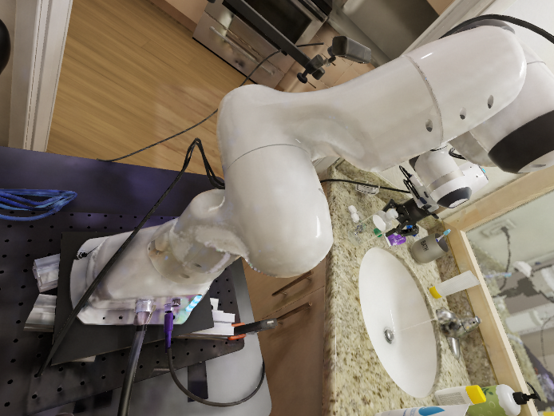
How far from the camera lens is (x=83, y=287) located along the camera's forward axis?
499 millimetres

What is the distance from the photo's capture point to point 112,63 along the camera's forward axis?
6.021 ft

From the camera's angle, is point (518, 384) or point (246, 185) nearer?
point (246, 185)

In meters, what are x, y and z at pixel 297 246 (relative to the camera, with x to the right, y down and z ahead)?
(0.023, 0.035, 0.281)

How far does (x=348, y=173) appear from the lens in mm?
1028

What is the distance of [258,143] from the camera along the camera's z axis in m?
0.318

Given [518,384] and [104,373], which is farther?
[518,384]

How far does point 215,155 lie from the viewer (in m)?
1.918

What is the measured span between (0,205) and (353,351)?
2.332 feet

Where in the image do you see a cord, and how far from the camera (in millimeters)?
(179,383), 501 millimeters

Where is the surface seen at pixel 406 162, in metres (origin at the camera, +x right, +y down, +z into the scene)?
(0.471, -0.165, 0.975)

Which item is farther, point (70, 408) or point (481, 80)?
point (70, 408)

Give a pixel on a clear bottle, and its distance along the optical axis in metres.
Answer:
[371, 223], 0.788 metres

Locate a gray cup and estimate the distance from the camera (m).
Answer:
[428,246], 0.961 m

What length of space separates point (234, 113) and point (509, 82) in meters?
0.291

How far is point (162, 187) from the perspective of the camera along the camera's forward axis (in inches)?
29.01

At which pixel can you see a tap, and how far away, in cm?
[457,332], 85.6 cm

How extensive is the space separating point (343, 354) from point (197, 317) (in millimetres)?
318

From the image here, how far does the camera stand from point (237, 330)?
0.637m

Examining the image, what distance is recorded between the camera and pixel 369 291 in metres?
0.998

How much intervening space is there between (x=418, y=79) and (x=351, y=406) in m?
0.609
